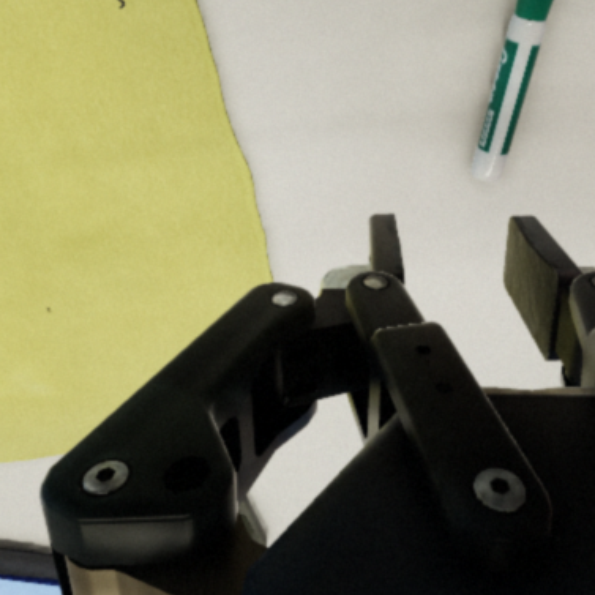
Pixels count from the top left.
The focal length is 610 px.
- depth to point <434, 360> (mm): 94
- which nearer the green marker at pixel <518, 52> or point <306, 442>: green marker at pixel <518, 52>
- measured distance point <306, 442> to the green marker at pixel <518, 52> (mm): 342
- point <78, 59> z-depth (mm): 311
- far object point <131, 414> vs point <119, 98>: point <119, 98>
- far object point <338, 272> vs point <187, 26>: point <187, 26>
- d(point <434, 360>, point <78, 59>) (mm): 288
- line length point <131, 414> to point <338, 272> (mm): 61
